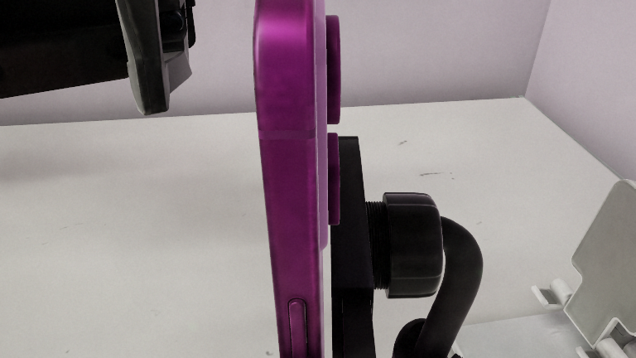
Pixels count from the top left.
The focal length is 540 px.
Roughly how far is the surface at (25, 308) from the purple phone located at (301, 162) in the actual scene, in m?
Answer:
~0.371 meters
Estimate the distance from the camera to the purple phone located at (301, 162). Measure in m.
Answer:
~0.072 meters
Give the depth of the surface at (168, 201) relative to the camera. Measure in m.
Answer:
~0.480 meters
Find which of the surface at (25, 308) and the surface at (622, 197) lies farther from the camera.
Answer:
The surface at (25, 308)
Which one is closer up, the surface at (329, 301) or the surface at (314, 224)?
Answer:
The surface at (314, 224)
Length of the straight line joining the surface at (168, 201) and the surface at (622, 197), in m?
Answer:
~0.350 meters
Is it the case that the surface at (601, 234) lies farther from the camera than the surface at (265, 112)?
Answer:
Yep
